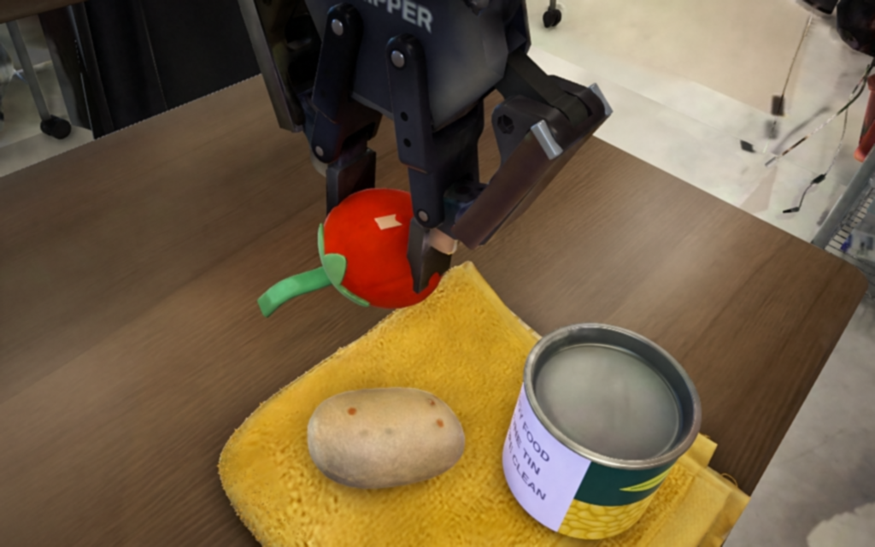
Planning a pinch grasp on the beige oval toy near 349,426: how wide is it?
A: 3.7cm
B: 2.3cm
A: 3.7cm
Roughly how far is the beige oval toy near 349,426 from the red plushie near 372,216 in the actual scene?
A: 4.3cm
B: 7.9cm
B: 7.9cm
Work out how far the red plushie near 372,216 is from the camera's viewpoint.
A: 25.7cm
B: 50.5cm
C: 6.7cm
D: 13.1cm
A: 25.7cm
